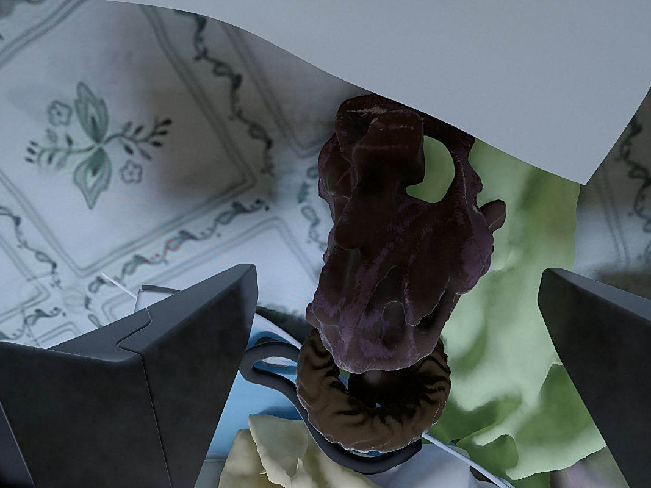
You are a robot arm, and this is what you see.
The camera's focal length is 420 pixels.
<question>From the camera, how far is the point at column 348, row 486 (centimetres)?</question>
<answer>about 14.9 cm</answer>
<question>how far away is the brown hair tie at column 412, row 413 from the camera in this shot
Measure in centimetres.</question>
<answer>about 13.7 cm</answer>
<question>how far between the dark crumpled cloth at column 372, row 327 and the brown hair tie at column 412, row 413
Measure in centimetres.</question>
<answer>about 5.0 cm</answer>
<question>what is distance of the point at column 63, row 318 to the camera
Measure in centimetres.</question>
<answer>about 17.6 cm</answer>
